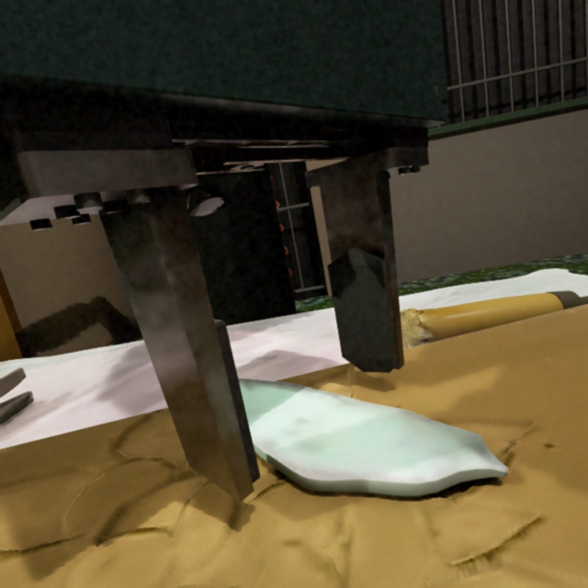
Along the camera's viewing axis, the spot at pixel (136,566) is 86 millimeters out.
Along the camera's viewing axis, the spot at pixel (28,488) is 125 millimeters out.
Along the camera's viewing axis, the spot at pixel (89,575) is 85 millimeters out.
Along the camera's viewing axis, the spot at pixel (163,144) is 63 millimeters out.
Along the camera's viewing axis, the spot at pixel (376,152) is 118 millimeters out.
